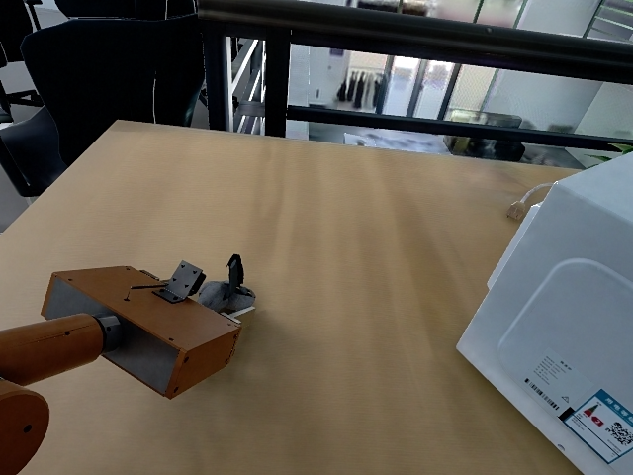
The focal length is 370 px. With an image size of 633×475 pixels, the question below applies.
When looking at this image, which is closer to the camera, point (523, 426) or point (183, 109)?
point (523, 426)

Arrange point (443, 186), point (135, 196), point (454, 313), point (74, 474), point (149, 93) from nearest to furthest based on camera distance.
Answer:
1. point (74, 474)
2. point (454, 313)
3. point (135, 196)
4. point (443, 186)
5. point (149, 93)

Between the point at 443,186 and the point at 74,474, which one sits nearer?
the point at 74,474

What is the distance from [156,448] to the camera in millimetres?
364

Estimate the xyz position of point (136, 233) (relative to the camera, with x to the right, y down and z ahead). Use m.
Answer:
(-0.288, -0.007, 0.596)

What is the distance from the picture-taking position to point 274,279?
0.553m

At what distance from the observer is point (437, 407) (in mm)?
430

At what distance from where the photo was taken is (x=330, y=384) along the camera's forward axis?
0.437 metres

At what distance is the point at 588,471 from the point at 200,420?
392 millimetres

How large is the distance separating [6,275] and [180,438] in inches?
13.59

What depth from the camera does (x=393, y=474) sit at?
1.217 feet

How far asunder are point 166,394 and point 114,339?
0.062 meters

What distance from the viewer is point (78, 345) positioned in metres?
0.271

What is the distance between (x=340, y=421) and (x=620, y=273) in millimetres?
296

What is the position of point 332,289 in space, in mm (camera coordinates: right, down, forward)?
(24, 77, 552)

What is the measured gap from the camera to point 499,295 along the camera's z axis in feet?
1.297

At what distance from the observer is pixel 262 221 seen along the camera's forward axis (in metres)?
0.656
